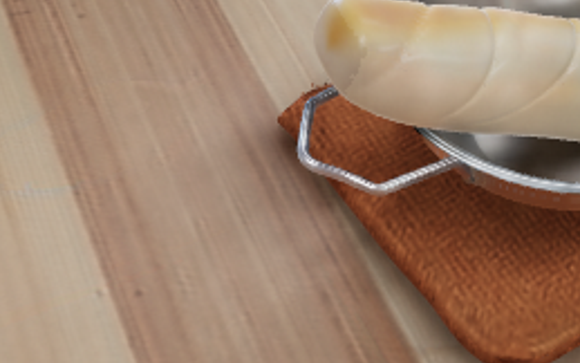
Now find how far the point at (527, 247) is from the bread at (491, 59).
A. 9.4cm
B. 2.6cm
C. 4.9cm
C. 4.9cm
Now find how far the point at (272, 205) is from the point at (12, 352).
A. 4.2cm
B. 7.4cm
B. 7.4cm
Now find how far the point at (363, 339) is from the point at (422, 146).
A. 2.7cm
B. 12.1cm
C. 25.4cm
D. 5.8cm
D. 5.8cm
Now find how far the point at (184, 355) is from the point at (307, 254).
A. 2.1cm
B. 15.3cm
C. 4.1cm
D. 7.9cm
C. 4.1cm
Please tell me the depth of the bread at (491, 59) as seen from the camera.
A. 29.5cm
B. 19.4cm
A. 29.5cm
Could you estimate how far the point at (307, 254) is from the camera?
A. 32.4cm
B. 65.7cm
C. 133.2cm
A. 32.4cm
